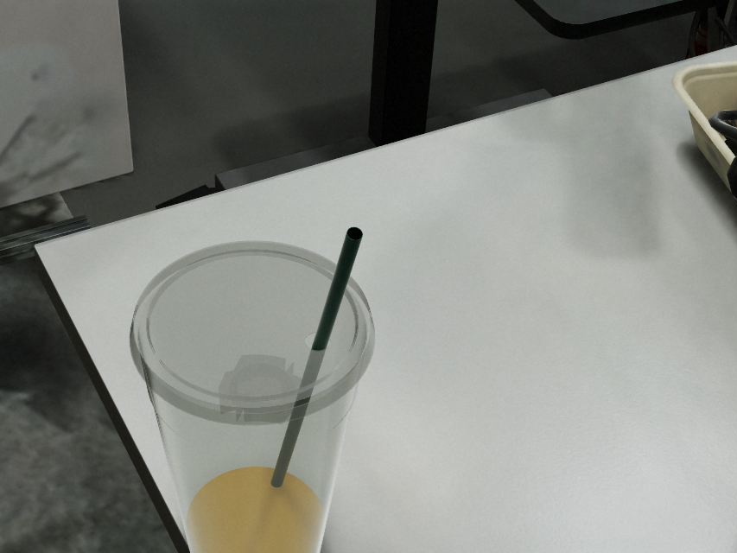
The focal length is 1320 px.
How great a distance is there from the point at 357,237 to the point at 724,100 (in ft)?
1.717

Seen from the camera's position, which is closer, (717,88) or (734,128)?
(734,128)

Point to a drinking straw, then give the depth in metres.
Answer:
(346,257), 0.499 metres

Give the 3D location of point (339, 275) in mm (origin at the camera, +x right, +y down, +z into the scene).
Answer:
(-11, 0, 509)

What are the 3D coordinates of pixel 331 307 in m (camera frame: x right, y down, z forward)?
(-0.015, 0.012, 0.528)

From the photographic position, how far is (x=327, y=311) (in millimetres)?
532

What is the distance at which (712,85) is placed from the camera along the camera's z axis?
932 millimetres

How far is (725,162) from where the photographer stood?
2.888ft

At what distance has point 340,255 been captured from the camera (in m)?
0.501

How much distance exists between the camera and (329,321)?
537mm

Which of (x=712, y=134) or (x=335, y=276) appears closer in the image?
(x=335, y=276)

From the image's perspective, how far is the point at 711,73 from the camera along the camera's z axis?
929mm

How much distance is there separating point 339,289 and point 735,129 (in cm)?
19.0

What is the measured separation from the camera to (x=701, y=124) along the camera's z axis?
87.6cm

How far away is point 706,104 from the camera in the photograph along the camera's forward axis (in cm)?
93.6

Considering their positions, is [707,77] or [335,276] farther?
[707,77]
